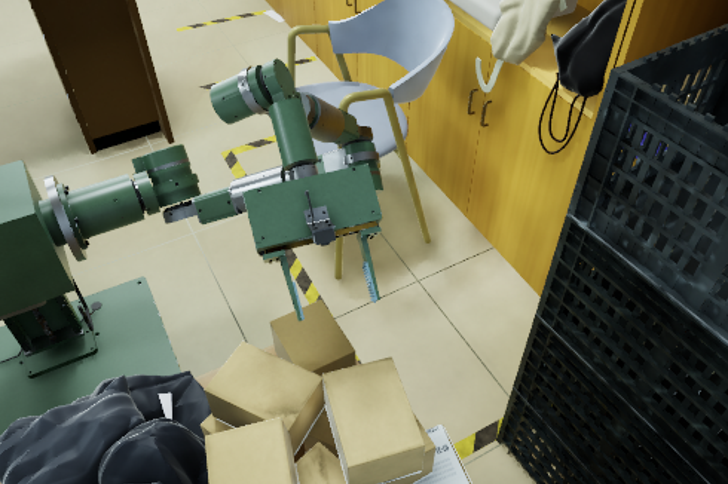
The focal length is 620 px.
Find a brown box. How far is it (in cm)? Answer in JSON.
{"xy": [364, 413], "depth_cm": 73.5}
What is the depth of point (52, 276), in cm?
113.7
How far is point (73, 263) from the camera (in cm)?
216.9
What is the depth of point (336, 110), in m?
0.960
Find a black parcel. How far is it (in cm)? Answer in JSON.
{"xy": [70, 455], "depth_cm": 79.8}
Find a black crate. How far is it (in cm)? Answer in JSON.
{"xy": [606, 440], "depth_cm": 125.8}
